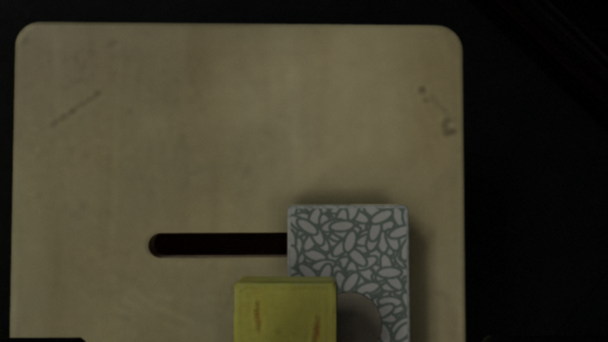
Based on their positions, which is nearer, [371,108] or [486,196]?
[371,108]

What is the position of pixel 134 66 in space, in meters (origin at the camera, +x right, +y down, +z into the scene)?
(-0.057, -0.035, 0.199)

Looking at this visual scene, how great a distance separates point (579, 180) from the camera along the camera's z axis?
315 millimetres

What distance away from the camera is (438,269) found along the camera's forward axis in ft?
0.654

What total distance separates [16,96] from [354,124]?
11.3cm

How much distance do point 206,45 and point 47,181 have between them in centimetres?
6.9

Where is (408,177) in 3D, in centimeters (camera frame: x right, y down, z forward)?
(3.5, 0.2, 20.0)

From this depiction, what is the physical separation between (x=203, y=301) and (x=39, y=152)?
73 mm

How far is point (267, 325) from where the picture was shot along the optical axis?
144 mm

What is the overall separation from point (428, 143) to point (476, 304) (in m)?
0.142

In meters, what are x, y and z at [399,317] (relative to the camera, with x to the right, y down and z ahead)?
(0.028, 0.044, 0.177)

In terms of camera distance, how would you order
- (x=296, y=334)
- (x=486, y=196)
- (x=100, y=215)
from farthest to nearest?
(x=486, y=196), (x=100, y=215), (x=296, y=334)

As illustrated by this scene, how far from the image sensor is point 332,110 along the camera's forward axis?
20.0 centimetres

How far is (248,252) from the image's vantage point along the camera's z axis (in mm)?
290

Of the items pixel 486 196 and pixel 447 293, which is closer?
pixel 447 293

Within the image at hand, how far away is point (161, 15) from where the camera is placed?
1.021ft

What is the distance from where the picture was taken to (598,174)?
1.033 ft

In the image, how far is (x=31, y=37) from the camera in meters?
0.198

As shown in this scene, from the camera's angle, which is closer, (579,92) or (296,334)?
(296,334)

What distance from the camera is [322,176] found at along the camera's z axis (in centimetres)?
19.9

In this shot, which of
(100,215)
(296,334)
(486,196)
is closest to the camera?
(296,334)

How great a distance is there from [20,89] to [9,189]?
0.127 meters

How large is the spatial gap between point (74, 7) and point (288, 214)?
0.659ft
